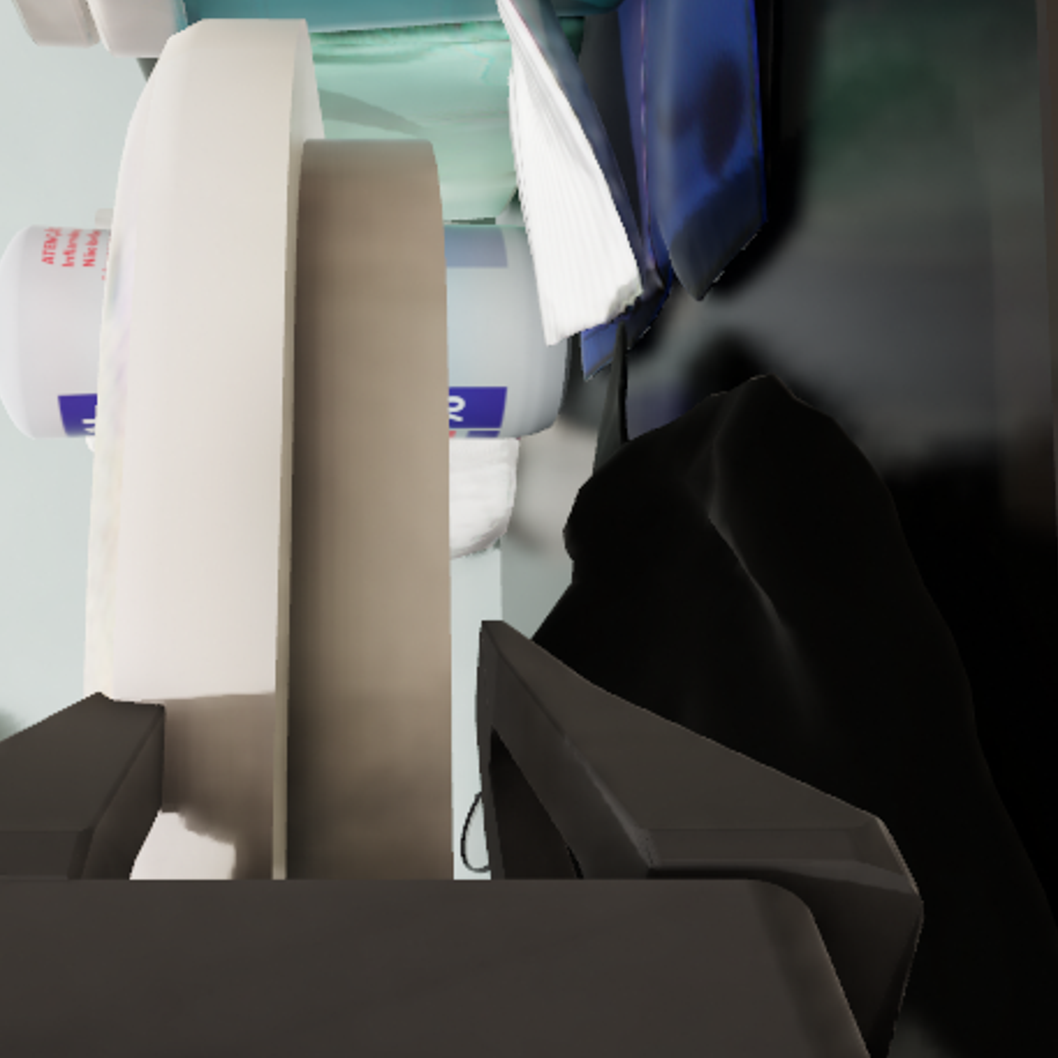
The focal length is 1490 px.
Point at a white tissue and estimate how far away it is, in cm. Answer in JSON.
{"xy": [603, 234], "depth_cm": 43.0}
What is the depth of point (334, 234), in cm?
16.3
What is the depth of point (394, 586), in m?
0.157
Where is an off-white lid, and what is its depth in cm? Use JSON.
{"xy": [327, 563], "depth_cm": 15.7}
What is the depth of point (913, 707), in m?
0.214
